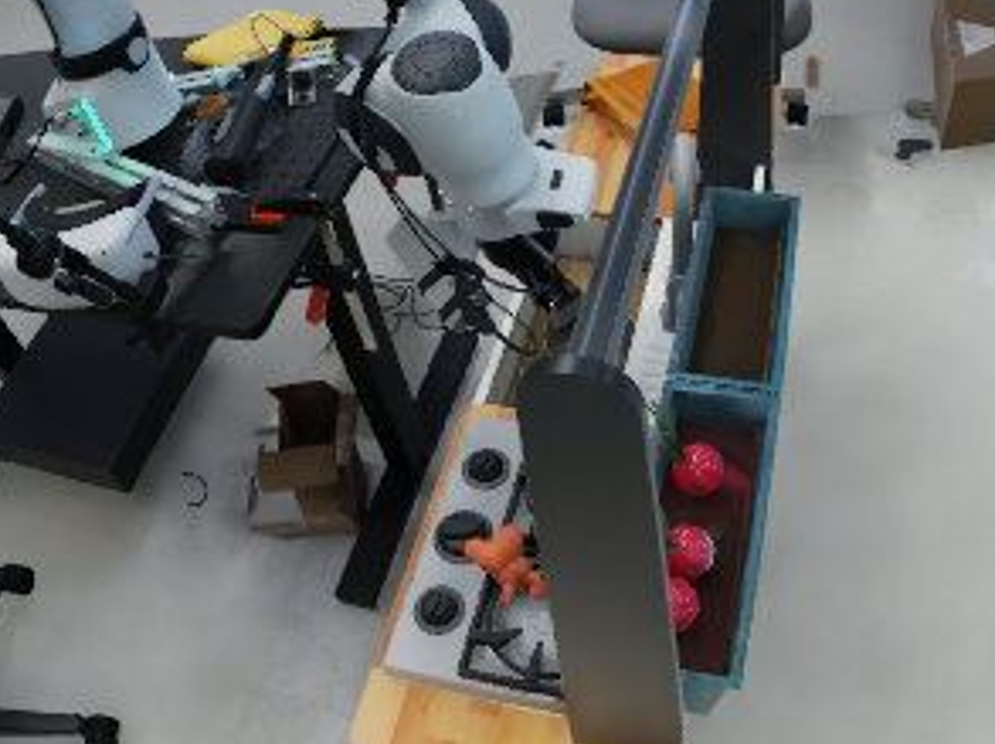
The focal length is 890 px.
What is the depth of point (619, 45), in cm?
160.0
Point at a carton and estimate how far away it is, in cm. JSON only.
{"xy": [341, 497], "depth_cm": 149.1}
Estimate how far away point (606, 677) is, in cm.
56.5
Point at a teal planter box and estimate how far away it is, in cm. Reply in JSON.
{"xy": [711, 691], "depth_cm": 62.3}
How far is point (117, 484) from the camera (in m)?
1.518
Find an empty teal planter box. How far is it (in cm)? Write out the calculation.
Location: (752, 215)
Edges: (686, 282), (791, 295)
Size in the image = sqrt((791 - 686)^2 + (295 - 282)^2) = 106 px
Real size: about 10.0 cm
Distance = focal length * real size / size in the image = 890 * 10.0 / 106 = 84.0 cm
